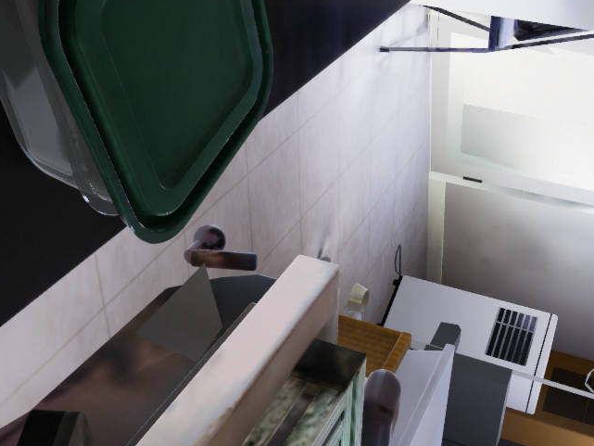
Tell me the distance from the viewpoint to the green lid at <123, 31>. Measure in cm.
roughly 19.3 cm
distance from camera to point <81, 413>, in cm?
roughly 11.5 cm
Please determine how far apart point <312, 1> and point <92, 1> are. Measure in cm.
roughly 22.1 cm
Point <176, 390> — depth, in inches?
roughly 18.6 in
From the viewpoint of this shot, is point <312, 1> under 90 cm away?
yes
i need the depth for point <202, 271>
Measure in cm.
roughly 58.8 cm
